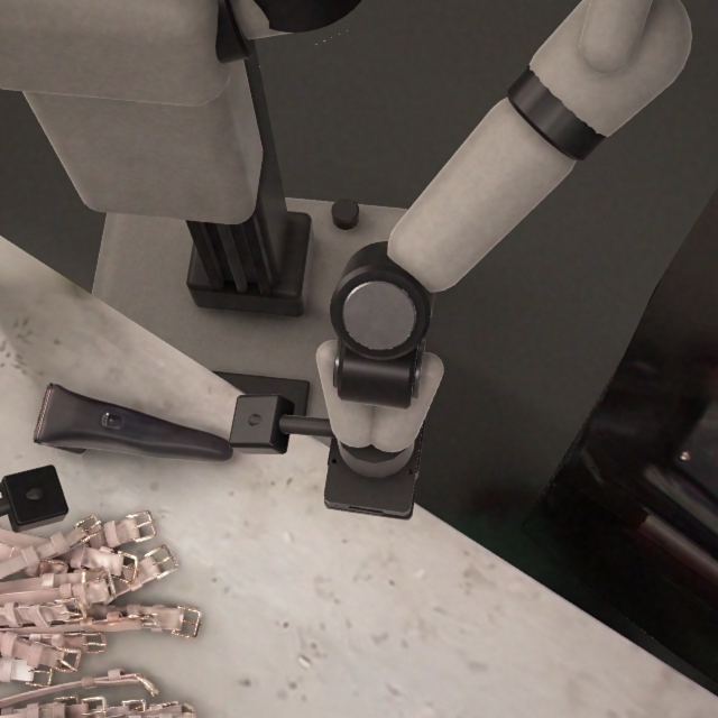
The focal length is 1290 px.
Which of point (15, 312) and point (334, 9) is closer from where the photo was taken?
point (334, 9)

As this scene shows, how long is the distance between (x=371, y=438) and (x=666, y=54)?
330mm

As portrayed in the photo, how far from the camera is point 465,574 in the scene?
115.9 cm

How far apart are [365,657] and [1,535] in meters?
0.350

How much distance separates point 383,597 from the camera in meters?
1.155

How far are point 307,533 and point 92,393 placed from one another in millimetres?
247

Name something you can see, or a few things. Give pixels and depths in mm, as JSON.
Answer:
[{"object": "loose pink buckle strap", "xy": [79, 642], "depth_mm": 1132}]

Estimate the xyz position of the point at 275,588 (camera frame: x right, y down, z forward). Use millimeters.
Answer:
(-75, 207, 1160)

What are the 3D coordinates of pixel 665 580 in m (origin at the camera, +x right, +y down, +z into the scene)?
(0.388, 0.280, 1.626)

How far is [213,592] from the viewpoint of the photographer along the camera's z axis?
116.0 centimetres

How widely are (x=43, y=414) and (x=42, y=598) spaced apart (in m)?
0.166

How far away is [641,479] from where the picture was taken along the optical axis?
142.8cm

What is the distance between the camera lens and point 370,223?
6.086 feet

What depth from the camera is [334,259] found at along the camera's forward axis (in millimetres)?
1840

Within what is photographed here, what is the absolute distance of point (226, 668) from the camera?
114.0 centimetres

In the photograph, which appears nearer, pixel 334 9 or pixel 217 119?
pixel 334 9

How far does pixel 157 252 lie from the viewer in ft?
6.070
